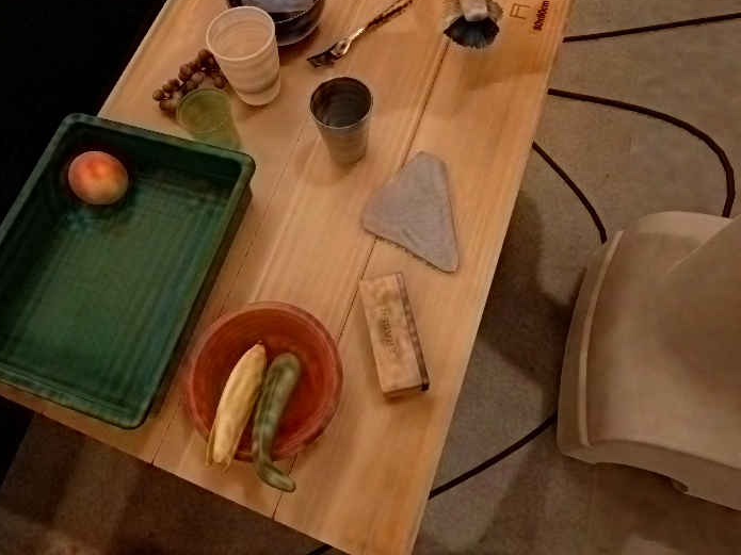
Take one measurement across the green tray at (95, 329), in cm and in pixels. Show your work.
Physical span ≈ 33.1 cm
Opposite edges: (37, 396), (152, 131)
Span in pixels = √((152 - 37)² + (396 - 131)²) = 289 px
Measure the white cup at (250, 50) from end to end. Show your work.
Physical span ≈ 12.6 cm
Opposite edges: (226, 10), (277, 95)
Span in pixels = √((277 - 226)² + (95 - 10)²) = 99 px
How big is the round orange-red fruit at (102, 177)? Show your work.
Physical span ≈ 7.1 cm
Opposite edges: (68, 177), (127, 177)
Span in pixels = 127 - 68 = 59 px
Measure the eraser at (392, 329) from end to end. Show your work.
Physical span ≈ 13.1 cm
Opposite edges: (381, 276), (407, 393)
Span in pixels = √((407 - 381)² + (393 - 276)²) = 120 px
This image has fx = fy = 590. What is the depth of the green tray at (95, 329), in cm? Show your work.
Distance from the camera = focal length · physical span / span in pixels = 590 · 33.1 / 289 = 67.6 cm
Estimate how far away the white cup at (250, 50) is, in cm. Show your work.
Distance from the camera = focal length · physical span / span in pixels = 590 · 12.6 / 99 = 75.1 cm
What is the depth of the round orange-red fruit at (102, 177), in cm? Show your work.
Distance from the camera = focal length · physical span / span in pixels = 590 · 7.1 / 59 = 71.0 cm
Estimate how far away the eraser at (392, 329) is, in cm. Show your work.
Distance from the camera = focal length · physical span / span in pixels = 590 · 13.1 / 120 = 64.4 cm
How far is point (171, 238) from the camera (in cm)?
74.6
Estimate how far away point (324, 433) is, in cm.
63.5
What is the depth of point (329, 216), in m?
0.738
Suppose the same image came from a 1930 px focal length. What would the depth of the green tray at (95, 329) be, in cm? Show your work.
Distance from the camera = focal length · physical span / span in pixels = 1930 · 33.1 / 289 = 221.0 cm
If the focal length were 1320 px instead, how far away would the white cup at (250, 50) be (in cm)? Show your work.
Distance from the camera = focal length · physical span / span in pixels = 1320 · 12.6 / 99 = 168.0 cm
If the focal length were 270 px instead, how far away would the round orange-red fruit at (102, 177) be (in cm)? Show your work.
Distance from the camera = focal length · physical span / span in pixels = 270 · 7.1 / 59 = 32.5 cm
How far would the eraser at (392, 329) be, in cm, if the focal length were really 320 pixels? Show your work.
Distance from the camera = focal length · physical span / span in pixels = 320 · 13.1 / 120 = 34.9 cm
